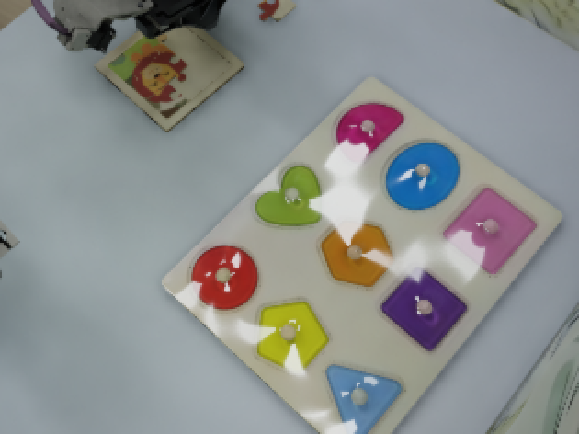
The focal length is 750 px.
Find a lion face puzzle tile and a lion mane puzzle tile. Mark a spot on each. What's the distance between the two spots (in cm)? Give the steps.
Lion face puzzle tile: at (146, 91), depth ≈ 74.9 cm
Lion mane puzzle tile: at (158, 102), depth ≈ 74.3 cm
Gap in the image plane ≈ 1.8 cm
Depth gap = 74.9 - 74.3 = 0.6 cm
Total distance = √(gap in the image plane² + depth gap²) = √(1.8² + 0.6²) = 1.9 cm
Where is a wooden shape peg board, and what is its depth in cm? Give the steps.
Position in the image: (368, 319)
Edge pixels: (273, 167), (462, 345)
Span in pixels = √((462 - 273)² + (345 - 167)²) = 260 px
Physical span ≈ 22.7 cm
Distance = focal length · physical span / span in pixels = 750 · 22.7 / 260 = 65.5 cm
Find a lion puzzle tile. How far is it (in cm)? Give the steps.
Position in the image: (151, 45)
Edge pixels: (130, 51), (166, 47)
Span in pixels = √((166 - 130)² + (51 - 47)²) = 36 px
Physical span ≈ 3.7 cm
Distance = focal length · physical span / span in pixels = 750 · 3.7 / 36 = 77.1 cm
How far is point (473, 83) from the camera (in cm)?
75.5
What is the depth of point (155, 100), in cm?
74.4
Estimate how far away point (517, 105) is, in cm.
74.3
